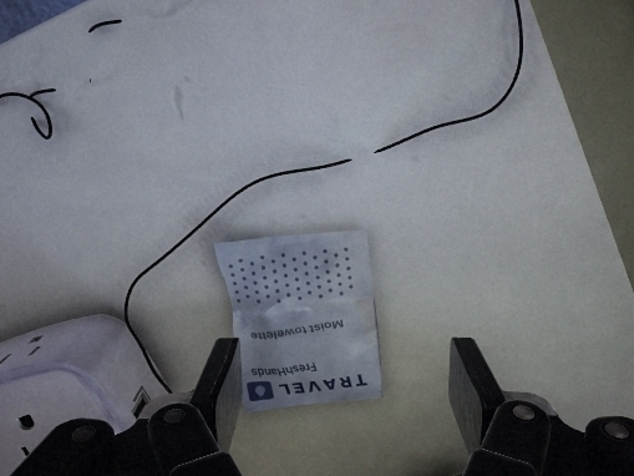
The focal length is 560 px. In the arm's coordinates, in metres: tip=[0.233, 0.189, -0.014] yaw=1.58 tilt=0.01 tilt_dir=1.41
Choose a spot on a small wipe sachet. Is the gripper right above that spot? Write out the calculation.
Small wipe sachet: at (304, 299)
Where the gripper would land: (340, 296)
Offset right in the picture: about -0.014 m
Offset up in the picture: about -0.001 m
Picture right, in the arm's axes = (cos(yaw), sin(yaw)) = (cos(1.58), sin(1.58)) = (-0.009, 1.000)
Picture up, in the arm's axes = (-sin(yaw), cos(yaw)) = (-1.000, -0.009)
Move = offset right * picture right + offset up * picture up = -0.014 * (-0.009, 1.000) + (-0.001) * (-1.000, -0.009) = (0.001, -0.014) m
New position = tip + move = (0.233, 0.189) + (0.001, -0.014) = (0.234, 0.175) m
Distance to move = sqrt(0.001^2 + (-0.014)^2) = 0.014 m
Lined up (within 0.02 m)? 0.014 < 0.02, so yes
